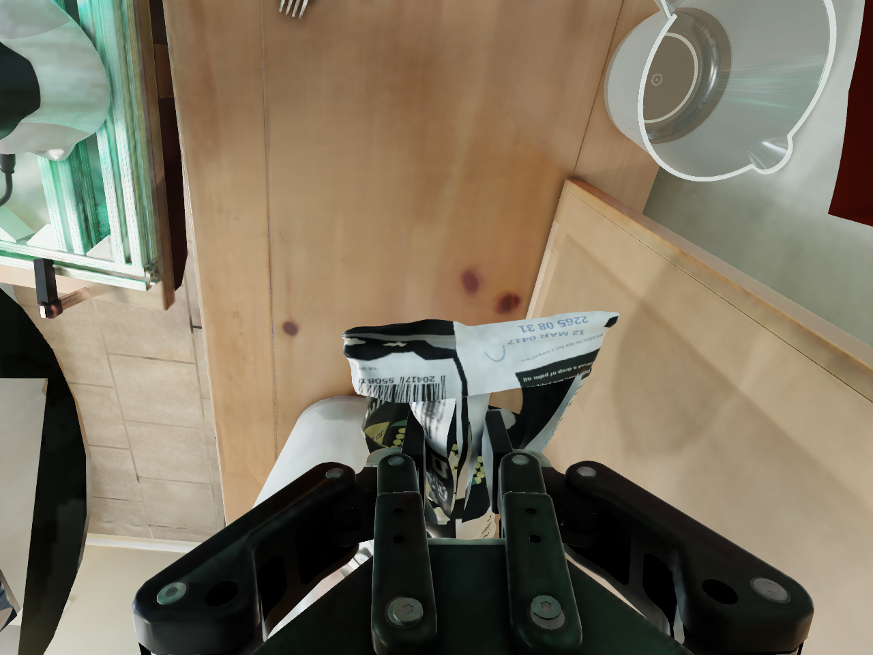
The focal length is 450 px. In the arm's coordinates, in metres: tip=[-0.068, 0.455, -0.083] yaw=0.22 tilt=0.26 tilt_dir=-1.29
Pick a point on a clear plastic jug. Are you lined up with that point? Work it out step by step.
Clear plastic jug: pixel (681, 102)
Going straight down, the gripper lands at: (451, 408)
Error right in the picture ~ 0.231 m
Error up in the picture ~ 0.100 m
Picture right, in the arm's axes = (cos(yaw), sin(yaw)) = (cos(0.22), sin(0.22)) = (0.976, 0.218)
Picture up, in the arm's axes = (-sin(yaw), cos(yaw)) = (-0.218, 0.976)
Move = error right * picture right + error up * picture up = 0.231 * (0.976, 0.218) + 0.100 * (-0.218, 0.976) = (0.204, 0.148) m
New position = tip + move = (-0.068, 0.455) + (0.204, 0.148) = (0.136, 0.603) m
Distance to move = sqrt(0.204**2 + 0.148**2) = 0.252 m
Lined up (within 0.02 m)? 0.252 >= 0.02, so no
